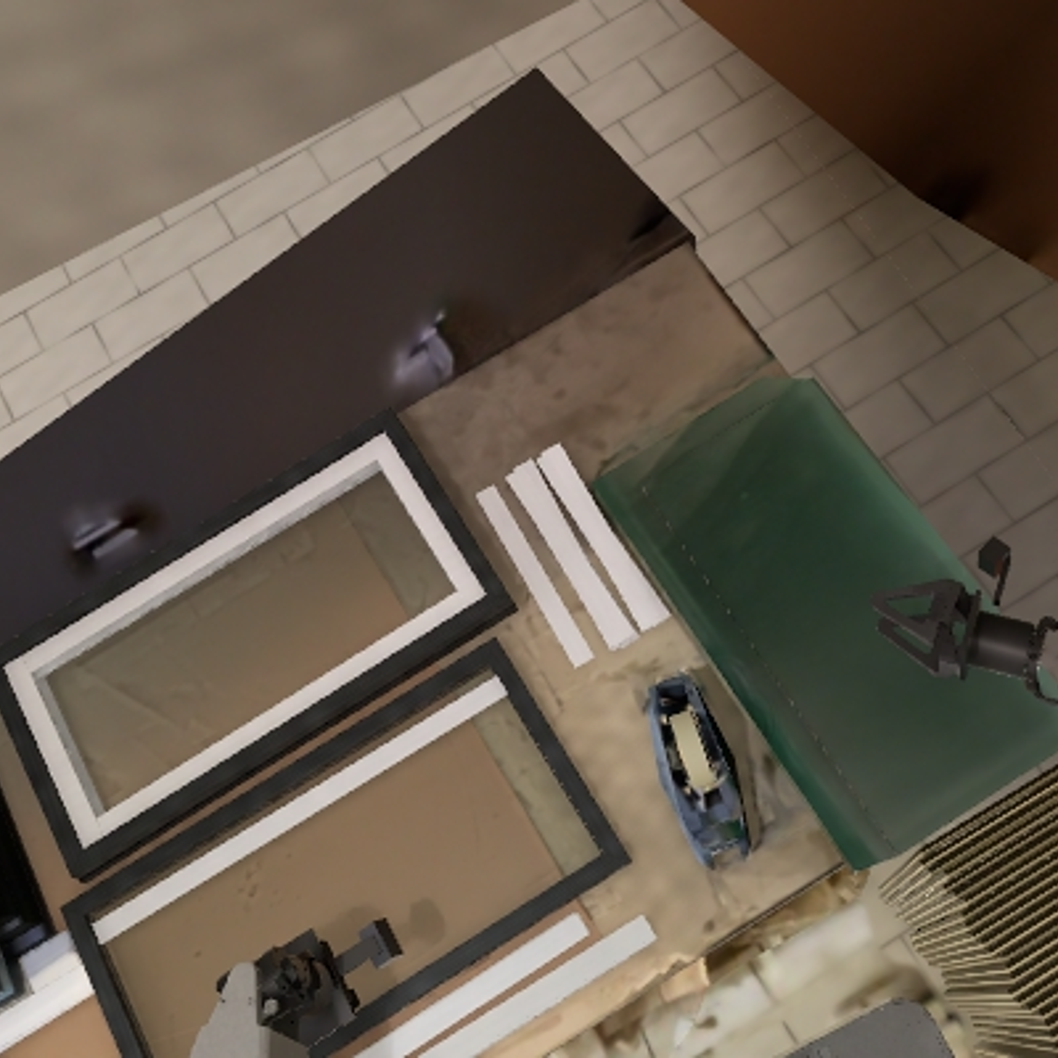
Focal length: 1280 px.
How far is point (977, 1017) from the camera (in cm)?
211.3
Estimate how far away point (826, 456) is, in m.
1.560
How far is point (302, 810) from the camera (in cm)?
154.6
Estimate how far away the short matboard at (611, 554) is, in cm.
169.4
